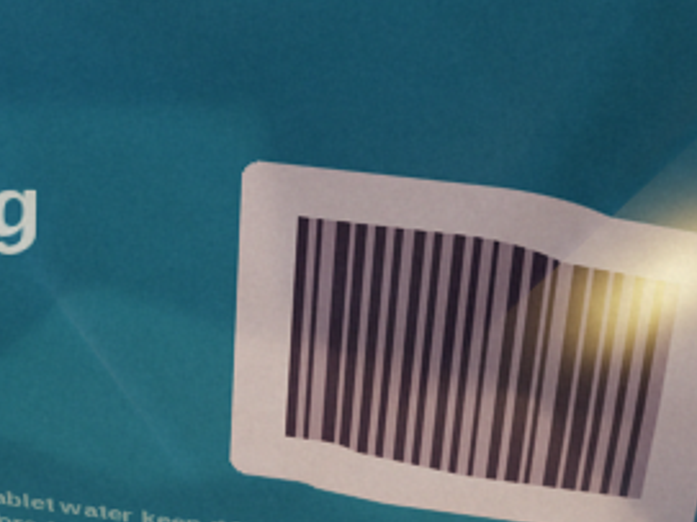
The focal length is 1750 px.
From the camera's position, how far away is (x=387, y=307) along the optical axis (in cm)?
9.9

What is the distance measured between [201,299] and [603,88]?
2.6cm

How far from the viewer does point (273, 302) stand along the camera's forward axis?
0.100m

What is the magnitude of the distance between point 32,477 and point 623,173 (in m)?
0.041

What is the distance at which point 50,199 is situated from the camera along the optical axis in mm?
98

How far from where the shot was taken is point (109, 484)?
0.351 ft

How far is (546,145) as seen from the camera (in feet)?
0.304

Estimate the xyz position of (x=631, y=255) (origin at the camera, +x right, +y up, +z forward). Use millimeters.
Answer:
(15, 0, 94)

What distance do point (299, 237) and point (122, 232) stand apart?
0.033 ft

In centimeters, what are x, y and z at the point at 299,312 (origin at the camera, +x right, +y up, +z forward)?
(-0.3, -0.3, 10.0)

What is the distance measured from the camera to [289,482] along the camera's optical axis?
0.348ft

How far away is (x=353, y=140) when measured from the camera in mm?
94

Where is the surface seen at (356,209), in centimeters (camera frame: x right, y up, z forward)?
(0.0, 0.3, 9.6)

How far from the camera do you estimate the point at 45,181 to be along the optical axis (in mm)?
97

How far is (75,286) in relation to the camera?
0.329 ft
